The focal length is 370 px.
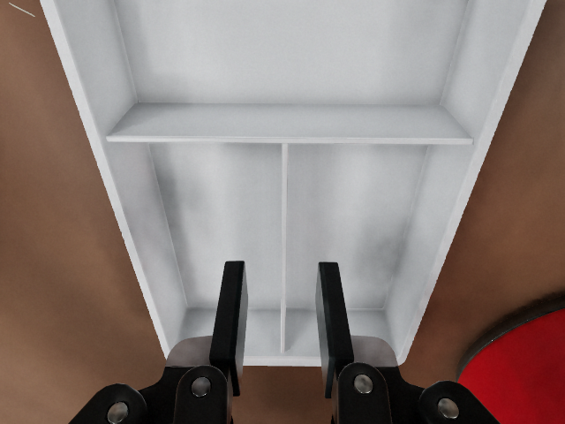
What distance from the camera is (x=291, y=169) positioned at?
17.6cm

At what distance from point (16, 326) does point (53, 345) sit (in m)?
0.029

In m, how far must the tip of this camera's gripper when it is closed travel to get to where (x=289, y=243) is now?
0.073

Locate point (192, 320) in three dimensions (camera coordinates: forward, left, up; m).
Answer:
(0.235, 0.058, -0.069)

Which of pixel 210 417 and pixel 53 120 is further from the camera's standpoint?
pixel 53 120

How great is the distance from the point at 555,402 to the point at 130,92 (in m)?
0.266

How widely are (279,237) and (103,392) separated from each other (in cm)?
12.6

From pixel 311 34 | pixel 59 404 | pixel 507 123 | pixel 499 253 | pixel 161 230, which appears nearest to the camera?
pixel 311 34

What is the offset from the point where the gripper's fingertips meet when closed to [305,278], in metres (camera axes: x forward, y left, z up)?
(0.091, -0.014, -0.016)

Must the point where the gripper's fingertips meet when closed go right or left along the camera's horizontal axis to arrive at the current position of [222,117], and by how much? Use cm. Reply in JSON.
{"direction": "left", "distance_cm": 2.4}

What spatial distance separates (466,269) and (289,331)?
114 millimetres

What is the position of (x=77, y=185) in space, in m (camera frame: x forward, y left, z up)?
(0.185, 0.103, 0.014)

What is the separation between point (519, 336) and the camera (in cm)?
23.2

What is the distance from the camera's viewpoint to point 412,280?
0.192 metres

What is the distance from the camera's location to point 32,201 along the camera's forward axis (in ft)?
0.629

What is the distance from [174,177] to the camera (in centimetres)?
17.9

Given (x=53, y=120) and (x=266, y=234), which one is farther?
(x=266, y=234)

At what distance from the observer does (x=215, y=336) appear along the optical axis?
103 millimetres

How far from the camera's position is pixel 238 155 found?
0.172m

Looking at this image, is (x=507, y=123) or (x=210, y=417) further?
(x=507, y=123)

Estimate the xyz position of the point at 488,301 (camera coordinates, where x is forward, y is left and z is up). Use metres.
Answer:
(0.239, -0.134, -0.058)

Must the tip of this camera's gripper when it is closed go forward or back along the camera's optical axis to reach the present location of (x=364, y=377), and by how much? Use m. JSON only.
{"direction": "back", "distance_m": 0.044}

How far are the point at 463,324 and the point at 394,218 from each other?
11.6 cm

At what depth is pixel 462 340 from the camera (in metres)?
0.266

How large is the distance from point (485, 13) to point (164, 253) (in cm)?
17.5

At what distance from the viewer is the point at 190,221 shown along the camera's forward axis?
196 millimetres

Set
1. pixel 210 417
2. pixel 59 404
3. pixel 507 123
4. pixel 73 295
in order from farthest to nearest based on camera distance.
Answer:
pixel 59 404, pixel 73 295, pixel 507 123, pixel 210 417
